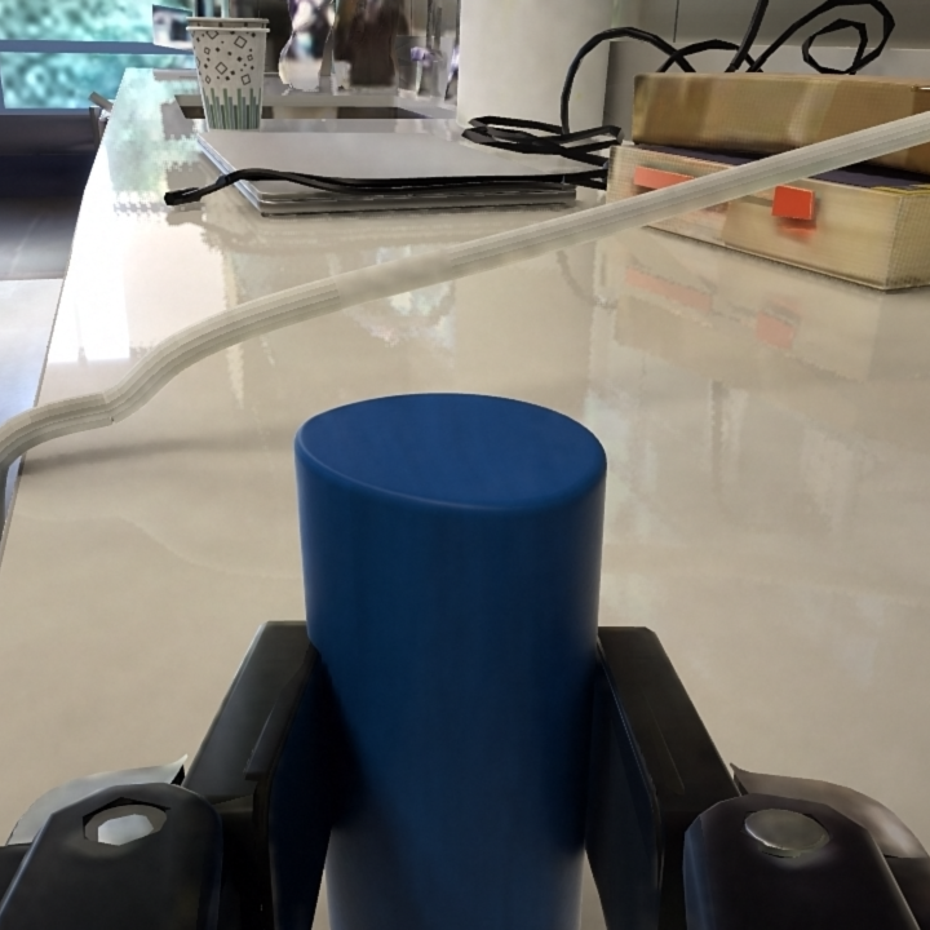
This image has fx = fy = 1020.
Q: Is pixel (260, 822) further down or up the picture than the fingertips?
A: In the picture, pixel (260, 822) appears further down.
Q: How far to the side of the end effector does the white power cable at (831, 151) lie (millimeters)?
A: Should be 123 millimeters right.
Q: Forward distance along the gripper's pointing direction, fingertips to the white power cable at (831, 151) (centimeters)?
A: Approximately 24.8 centimeters.
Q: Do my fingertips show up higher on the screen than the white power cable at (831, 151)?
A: No.
